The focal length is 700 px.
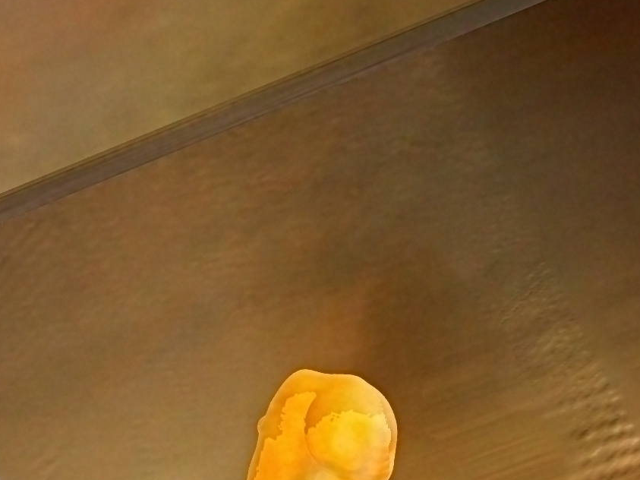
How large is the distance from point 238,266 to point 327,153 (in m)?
0.041

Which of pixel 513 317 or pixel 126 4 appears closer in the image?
pixel 126 4

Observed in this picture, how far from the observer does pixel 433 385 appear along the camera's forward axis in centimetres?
20.0

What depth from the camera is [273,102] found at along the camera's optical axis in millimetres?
82

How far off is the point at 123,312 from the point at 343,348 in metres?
0.064

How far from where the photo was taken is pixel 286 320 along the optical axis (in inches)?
7.89

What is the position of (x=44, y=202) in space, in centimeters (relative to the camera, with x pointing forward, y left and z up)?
(8.7, 3.4, 0.5)

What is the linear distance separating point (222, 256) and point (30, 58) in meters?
0.128

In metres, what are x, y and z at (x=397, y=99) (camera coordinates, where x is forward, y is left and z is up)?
(0.199, -0.022, 0.040)

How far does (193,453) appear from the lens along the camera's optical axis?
0.662 ft

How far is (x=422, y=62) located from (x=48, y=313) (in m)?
0.129

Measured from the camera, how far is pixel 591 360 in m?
0.199

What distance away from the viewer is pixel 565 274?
0.652 ft

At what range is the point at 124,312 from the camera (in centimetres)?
20.1

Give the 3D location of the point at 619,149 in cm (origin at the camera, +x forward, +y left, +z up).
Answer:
(19.8, -8.4, 2.5)

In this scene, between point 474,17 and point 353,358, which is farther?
point 353,358

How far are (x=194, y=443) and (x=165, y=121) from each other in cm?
14.8

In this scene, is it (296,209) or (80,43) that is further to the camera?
(296,209)

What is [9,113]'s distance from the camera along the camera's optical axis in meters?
0.075

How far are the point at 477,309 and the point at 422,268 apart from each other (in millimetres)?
19

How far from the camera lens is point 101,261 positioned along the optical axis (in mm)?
201
